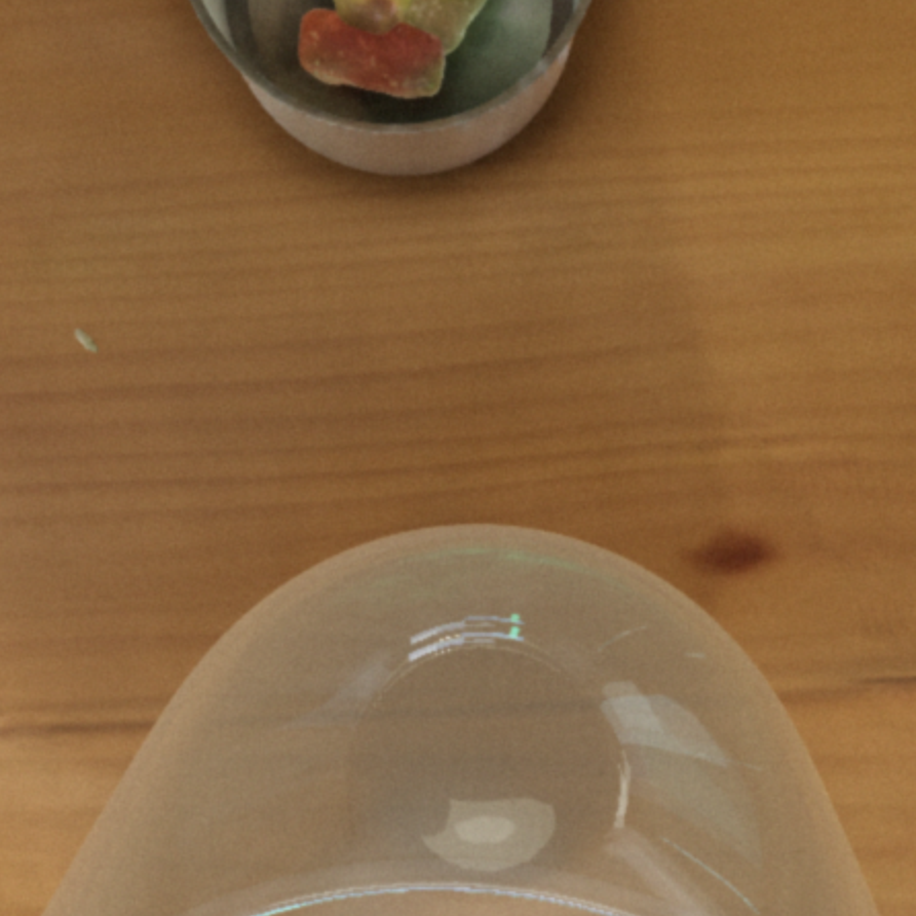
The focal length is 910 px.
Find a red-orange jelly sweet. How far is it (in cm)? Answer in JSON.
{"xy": [401, 70], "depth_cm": 14.7}
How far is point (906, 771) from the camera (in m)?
0.159
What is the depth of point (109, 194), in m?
0.158
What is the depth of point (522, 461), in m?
0.158
